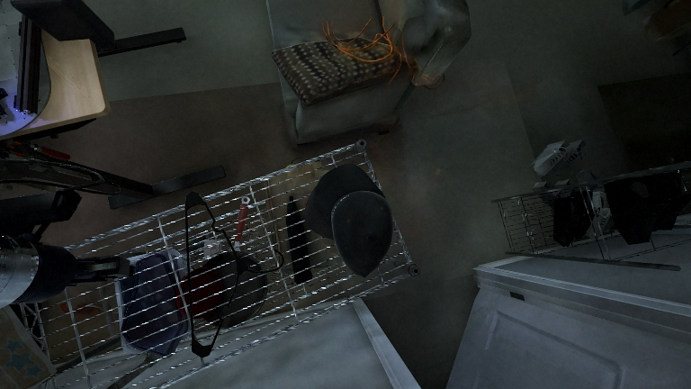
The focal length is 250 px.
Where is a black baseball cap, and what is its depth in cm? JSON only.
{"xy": [363, 217], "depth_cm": 53.7}
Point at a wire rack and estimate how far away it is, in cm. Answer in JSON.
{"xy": [135, 374], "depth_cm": 76.2}
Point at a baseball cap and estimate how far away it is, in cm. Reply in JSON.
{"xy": [312, 222], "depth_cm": 65.6}
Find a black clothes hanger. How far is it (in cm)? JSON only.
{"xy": [193, 201], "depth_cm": 64.0}
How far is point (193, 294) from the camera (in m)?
0.798
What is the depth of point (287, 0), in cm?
136.4
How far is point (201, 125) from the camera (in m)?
1.675
